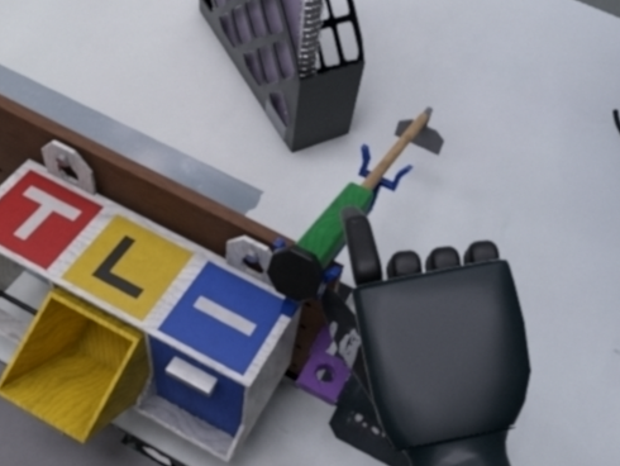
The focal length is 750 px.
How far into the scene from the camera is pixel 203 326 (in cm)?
50.7

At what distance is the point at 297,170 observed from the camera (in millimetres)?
774

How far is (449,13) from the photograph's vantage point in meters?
0.95

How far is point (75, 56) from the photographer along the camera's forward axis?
2.730 feet

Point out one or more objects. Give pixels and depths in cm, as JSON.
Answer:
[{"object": "black rack", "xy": [329, 93], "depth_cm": 73.3}, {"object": "blue bin", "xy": [225, 407], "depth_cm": 53.4}, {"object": "case", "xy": [42, 208], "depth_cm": 54.5}, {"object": "hoe", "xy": [287, 272], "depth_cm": 43.2}]

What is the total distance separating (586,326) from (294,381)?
11.32 inches

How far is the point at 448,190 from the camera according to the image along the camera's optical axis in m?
0.78

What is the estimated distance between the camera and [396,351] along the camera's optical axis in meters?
0.37

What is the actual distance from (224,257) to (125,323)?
0.268ft

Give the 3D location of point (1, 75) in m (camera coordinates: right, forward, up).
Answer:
(-0.328, 0.804, 0.169)

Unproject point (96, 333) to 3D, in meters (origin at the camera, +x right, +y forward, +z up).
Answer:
(-0.165, 0.592, -0.077)

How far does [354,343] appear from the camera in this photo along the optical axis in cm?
43.8

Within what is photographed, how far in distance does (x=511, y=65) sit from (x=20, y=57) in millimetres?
572

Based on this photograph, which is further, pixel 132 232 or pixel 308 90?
pixel 308 90

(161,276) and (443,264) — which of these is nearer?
(443,264)

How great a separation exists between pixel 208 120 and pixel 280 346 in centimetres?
34.8

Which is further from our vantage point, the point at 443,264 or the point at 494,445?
the point at 443,264

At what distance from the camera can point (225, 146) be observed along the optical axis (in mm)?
782
